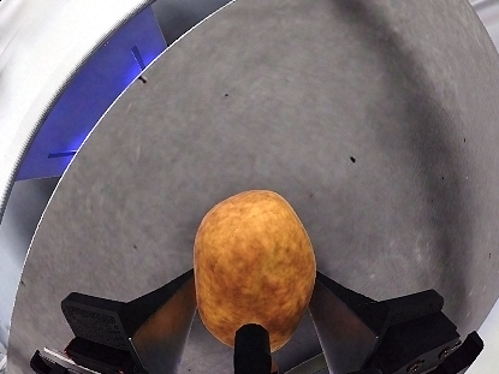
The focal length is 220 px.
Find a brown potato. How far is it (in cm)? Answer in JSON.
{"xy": [262, 231], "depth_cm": 8.5}
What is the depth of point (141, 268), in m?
0.141
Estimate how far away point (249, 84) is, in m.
0.130
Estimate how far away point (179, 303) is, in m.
0.092
